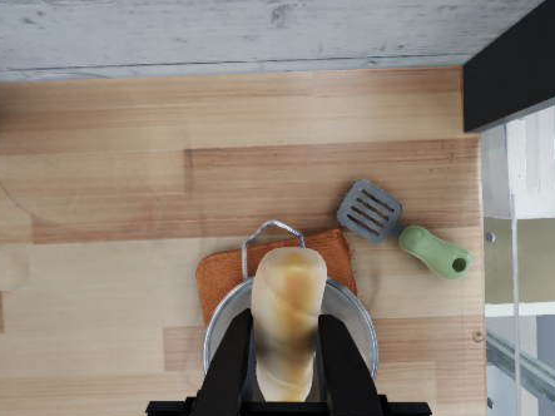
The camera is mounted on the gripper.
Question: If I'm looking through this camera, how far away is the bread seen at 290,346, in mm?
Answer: Around 113 millimetres.

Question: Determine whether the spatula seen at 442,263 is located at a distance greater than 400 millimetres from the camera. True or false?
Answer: False.

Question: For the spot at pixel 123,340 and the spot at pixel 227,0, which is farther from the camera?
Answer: The spot at pixel 123,340.

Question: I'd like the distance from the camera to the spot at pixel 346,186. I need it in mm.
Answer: Around 172 millimetres.

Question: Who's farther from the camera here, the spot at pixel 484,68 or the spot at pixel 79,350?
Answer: The spot at pixel 79,350.

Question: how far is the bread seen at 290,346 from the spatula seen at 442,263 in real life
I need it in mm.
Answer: Around 105 millimetres.

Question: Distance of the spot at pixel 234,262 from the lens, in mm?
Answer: Around 168 millimetres.

